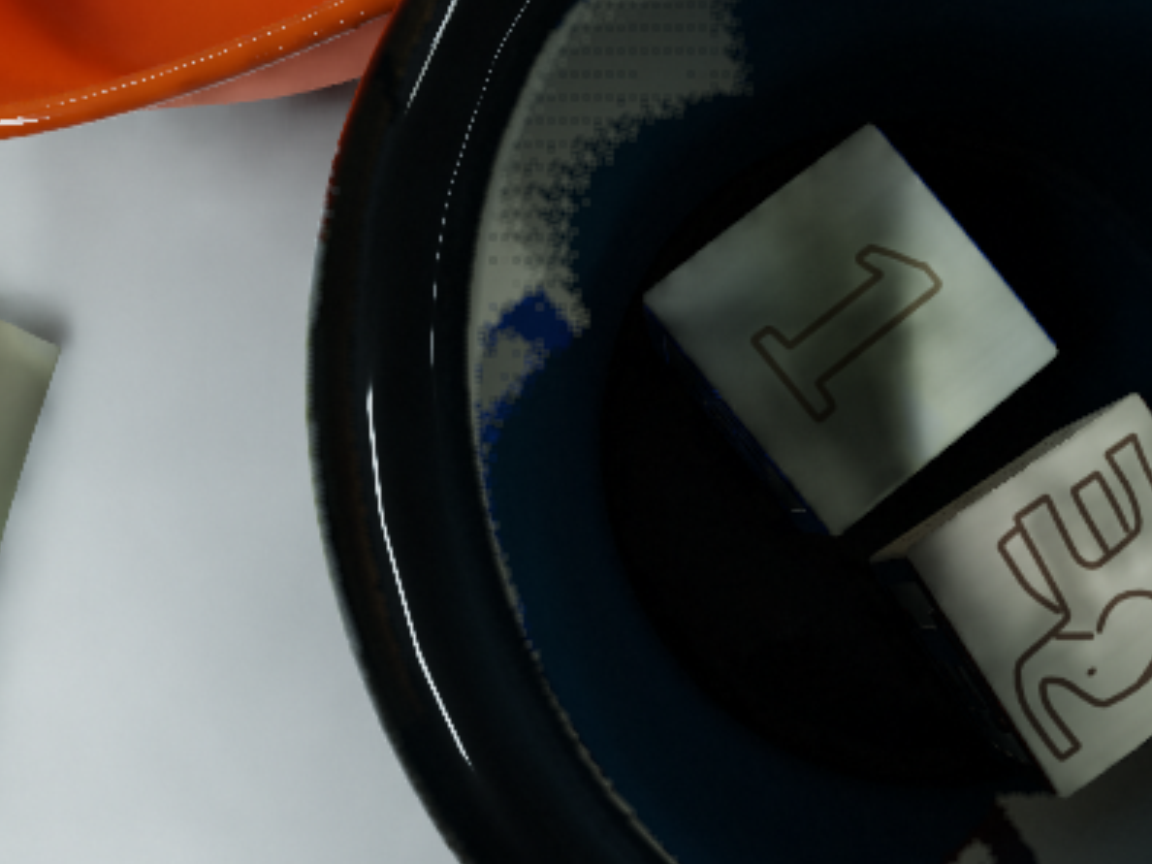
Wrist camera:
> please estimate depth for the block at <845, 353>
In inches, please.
Roughly 4.2 inches.
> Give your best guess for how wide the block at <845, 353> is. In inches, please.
Roughly 1.3 inches.
